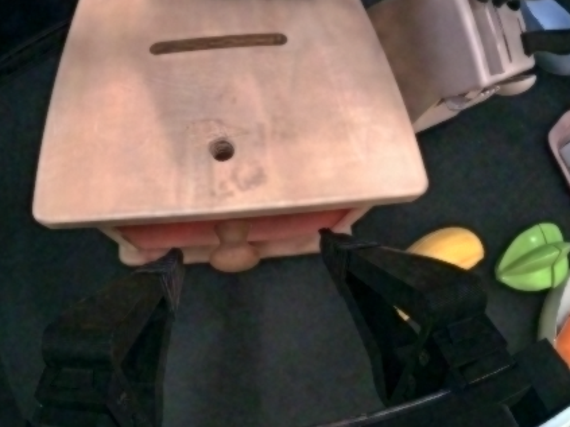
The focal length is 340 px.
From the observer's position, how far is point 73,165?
10.7 cm

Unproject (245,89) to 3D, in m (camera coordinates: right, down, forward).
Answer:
(-0.014, -0.047, 0.124)

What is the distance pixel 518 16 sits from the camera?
15.6 cm

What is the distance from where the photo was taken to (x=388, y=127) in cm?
12.7

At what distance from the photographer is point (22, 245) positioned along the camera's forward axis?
195mm

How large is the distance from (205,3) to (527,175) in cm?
30.3

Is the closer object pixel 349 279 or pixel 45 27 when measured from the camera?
pixel 349 279

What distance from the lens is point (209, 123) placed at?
0.118 metres

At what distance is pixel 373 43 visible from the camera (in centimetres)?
14.0

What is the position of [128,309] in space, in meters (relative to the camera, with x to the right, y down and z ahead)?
(-0.041, 0.027, 0.083)

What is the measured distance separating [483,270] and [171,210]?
0.235 meters

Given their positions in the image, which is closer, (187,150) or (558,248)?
(187,150)

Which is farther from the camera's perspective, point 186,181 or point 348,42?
point 348,42

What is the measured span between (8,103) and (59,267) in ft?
0.557

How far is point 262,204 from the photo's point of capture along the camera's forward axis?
0.368ft

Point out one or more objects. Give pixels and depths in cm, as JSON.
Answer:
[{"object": "green toy vegetable", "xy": [526, 275], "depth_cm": 20.9}, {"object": "wooden toy coin box", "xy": [130, 135], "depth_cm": 11.3}]

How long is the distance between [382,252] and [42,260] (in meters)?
0.217

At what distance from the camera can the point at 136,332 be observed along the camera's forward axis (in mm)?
86
